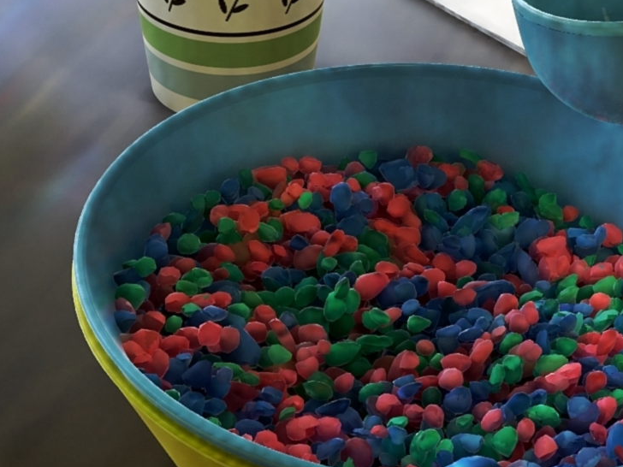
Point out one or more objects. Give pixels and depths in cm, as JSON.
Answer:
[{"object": "red stone", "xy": [368, 281], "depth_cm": 40.8}]

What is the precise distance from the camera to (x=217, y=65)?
551mm

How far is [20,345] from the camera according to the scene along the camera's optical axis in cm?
46.5

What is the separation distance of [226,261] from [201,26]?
0.15 meters

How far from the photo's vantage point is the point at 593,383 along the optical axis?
0.38 metres

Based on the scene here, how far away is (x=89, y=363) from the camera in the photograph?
1.506 feet

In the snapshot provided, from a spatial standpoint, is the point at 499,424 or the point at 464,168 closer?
the point at 499,424

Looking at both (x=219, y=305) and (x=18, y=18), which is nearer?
(x=219, y=305)

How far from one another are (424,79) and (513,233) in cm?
5.2

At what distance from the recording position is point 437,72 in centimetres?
45.8

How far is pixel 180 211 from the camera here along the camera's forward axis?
43.0cm

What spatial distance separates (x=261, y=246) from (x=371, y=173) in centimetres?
5.0

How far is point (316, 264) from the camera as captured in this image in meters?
0.42

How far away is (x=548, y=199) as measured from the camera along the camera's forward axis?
0.45 m

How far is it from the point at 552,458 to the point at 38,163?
242mm

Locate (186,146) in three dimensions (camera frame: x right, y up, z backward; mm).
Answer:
(-34, 23, -432)

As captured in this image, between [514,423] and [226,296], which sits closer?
[514,423]

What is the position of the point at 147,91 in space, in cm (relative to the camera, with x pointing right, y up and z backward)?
(-6.0, 5.2, -58.6)
